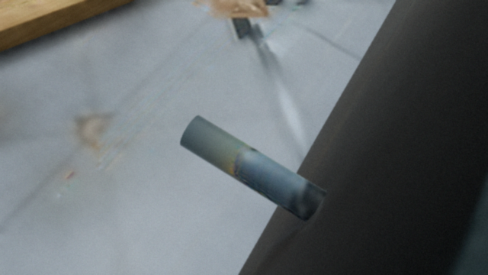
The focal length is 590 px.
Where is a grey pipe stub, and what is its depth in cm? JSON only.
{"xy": [249, 160], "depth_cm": 33.2}
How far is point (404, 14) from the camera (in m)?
0.527
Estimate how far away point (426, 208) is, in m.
0.177
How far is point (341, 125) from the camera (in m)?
0.437
